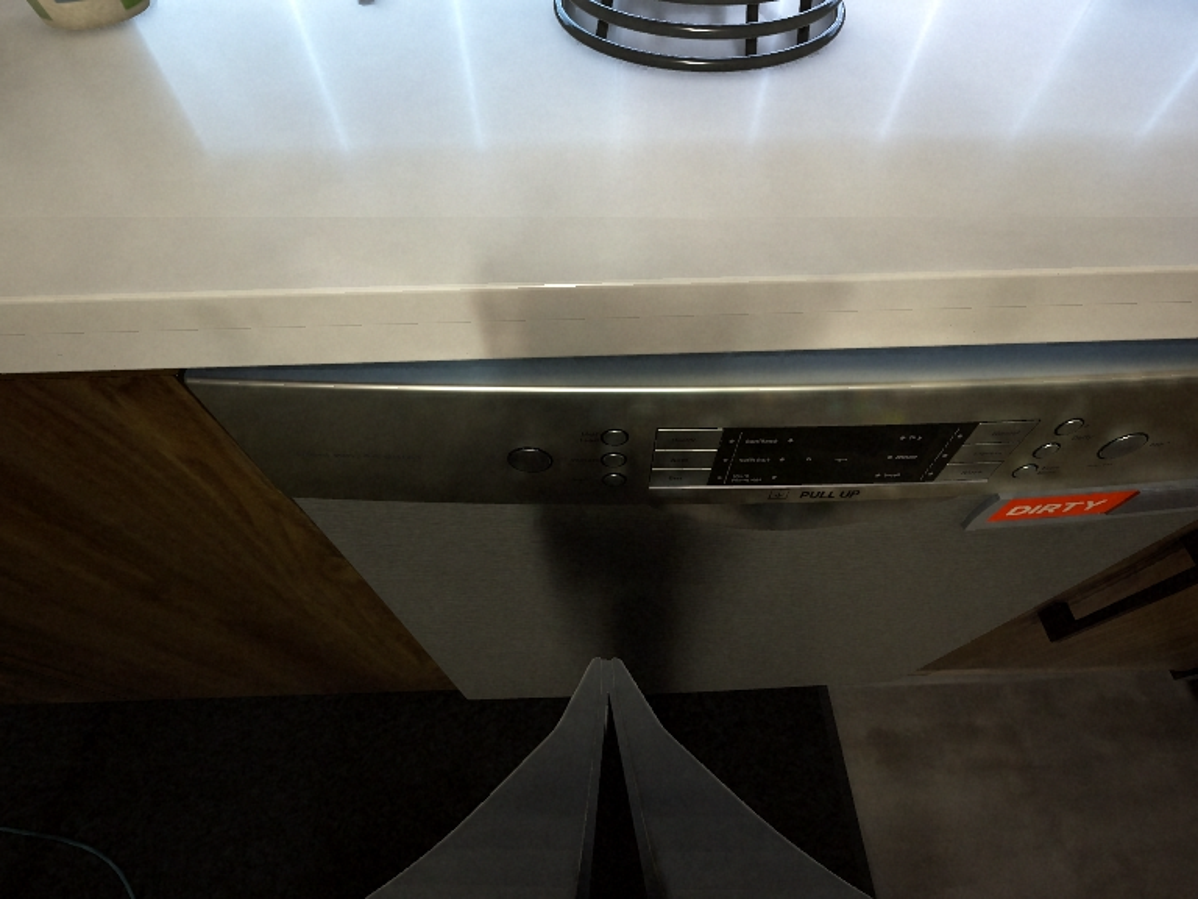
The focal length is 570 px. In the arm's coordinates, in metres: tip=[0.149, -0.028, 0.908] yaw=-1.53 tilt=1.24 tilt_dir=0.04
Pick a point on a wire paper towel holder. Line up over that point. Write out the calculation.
Wire paper towel holder: pixel (641, 58)
Where the gripper would land: (599, 814)
Offset right in the picture ≈ 0.023 m
Offset up in the picture ≈ 0.306 m
Picture right, in the arm's axes = (cos(yaw), sin(yaw)) = (cos(-1.53), sin(-1.53)) = (0.041, -0.999)
Picture up, in the arm's axes = (-sin(yaw), cos(yaw)) = (0.999, 0.041)
Move = offset right × picture right + offset up × picture up = 0.023 × (0.041, -0.999) + 0.306 × (0.999, 0.041) = (0.307, -0.010) m
Target = tip + move = (0.149, -0.028) + (0.307, -0.010) = (0.456, -0.038) m
Distance to move = √(0.307² + (-0.010)²) = 0.307 m
Lined up before moving (within 0.02 m)? 0.307 ≥ 0.02, so no
